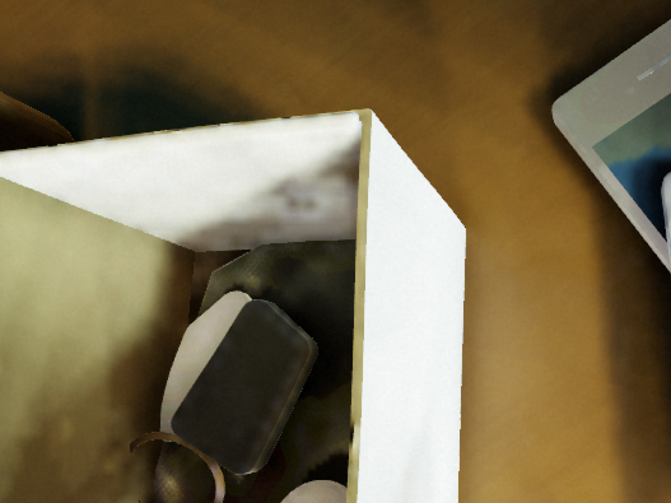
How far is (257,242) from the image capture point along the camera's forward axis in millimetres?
199

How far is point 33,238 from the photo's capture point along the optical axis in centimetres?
15.8

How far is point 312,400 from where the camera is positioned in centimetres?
18.5

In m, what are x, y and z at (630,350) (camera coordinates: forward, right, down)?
(0.170, 0.072, 0.024)

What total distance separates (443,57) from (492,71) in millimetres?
15

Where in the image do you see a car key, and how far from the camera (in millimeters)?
(242, 389), 180 millimeters

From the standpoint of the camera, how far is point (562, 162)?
18.5 cm

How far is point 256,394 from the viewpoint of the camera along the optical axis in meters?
0.179

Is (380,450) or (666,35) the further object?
(666,35)

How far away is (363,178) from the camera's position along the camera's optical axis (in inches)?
4.44

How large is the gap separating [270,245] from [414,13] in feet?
0.261

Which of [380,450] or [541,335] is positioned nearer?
[380,450]

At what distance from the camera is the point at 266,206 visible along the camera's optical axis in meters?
0.162

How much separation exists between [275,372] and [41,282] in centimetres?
5.7

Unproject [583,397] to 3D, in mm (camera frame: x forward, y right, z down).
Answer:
(172, 61, 36)

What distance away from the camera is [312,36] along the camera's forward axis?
221mm

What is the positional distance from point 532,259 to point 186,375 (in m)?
0.096
